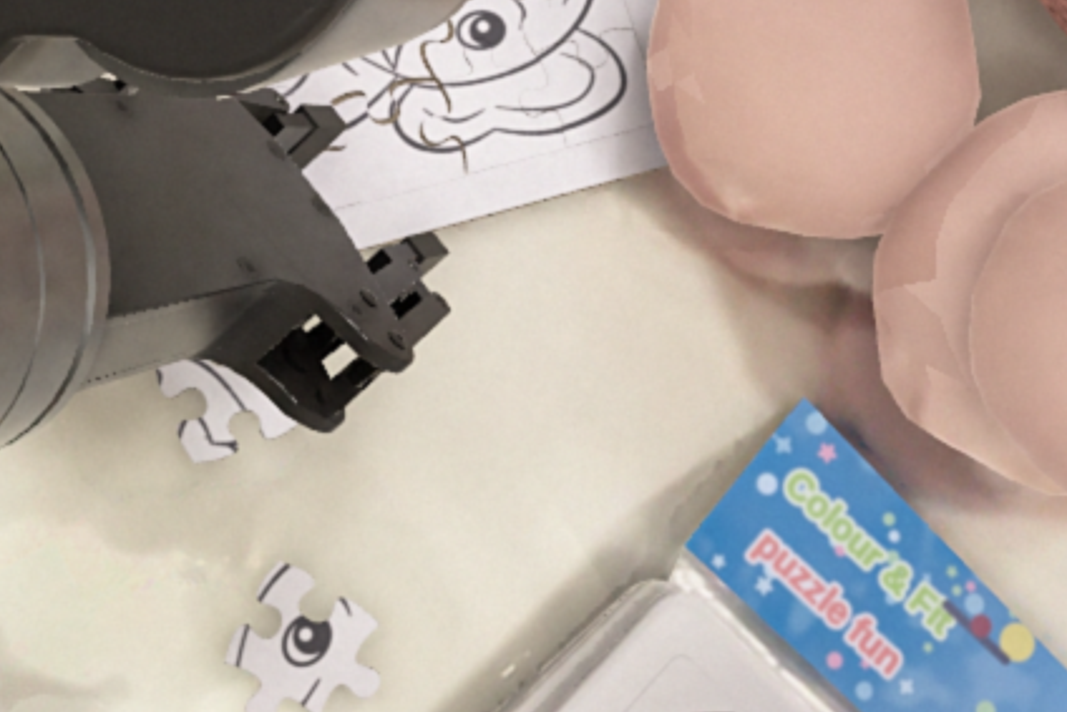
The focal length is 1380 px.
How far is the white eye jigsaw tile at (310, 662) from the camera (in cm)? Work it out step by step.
Physical span ≈ 3.7 cm
Endpoints: (241, 626), (372, 695)
Span in the image = √((372 - 241)² + (695 - 626)²) = 148 px
Depth = focal length × physical span / span in the image = 1380 × 3.7 / 148 = 34.5 cm
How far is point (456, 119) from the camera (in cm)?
37.3
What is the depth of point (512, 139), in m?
0.38
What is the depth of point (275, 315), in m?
0.25
